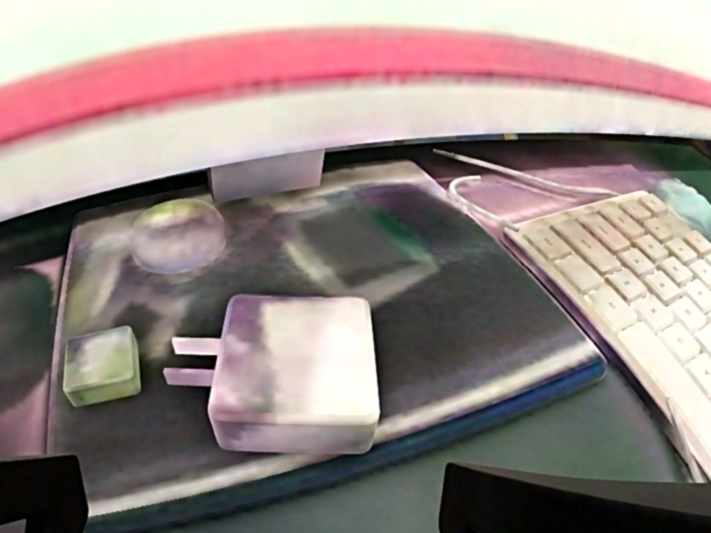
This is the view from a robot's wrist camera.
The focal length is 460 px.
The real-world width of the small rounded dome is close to 4.1 centimeters.
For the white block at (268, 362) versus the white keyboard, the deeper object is the white keyboard.
